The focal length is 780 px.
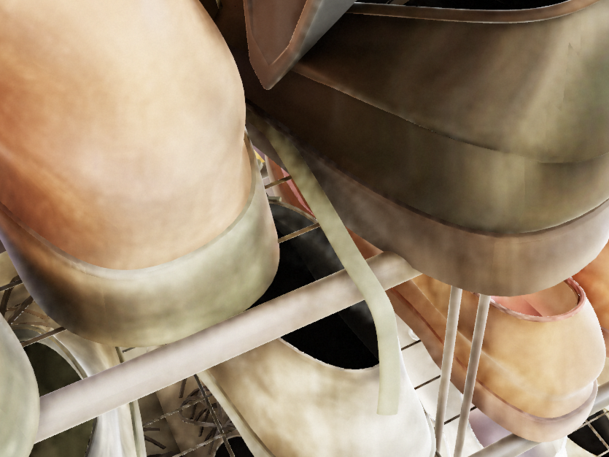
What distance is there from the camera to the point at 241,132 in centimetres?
21.4

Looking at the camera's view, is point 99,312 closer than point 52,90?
No

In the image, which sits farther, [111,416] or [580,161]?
[111,416]

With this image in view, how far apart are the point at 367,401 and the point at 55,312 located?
158 mm

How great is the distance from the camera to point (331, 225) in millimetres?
249

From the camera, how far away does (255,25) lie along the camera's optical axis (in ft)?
0.822

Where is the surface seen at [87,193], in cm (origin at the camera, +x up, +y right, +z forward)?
(0.9, -5.6, 20.0)

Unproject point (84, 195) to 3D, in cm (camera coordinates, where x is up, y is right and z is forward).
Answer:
(0.9, -5.7, 20.1)

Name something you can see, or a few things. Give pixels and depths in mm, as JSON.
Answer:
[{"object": "brown boot", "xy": [104, 193], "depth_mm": 200}, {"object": "shoe rack", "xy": [240, 340], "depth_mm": 246}]

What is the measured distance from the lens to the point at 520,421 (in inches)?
16.67

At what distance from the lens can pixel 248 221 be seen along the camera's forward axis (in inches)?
9.30

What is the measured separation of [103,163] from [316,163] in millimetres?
88

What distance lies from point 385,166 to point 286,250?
0.853ft

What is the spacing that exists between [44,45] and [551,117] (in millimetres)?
126

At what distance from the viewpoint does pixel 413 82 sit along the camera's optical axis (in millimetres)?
217

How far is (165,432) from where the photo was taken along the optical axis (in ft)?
2.080

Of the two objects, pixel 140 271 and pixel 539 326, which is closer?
pixel 140 271

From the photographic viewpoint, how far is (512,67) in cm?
19.9
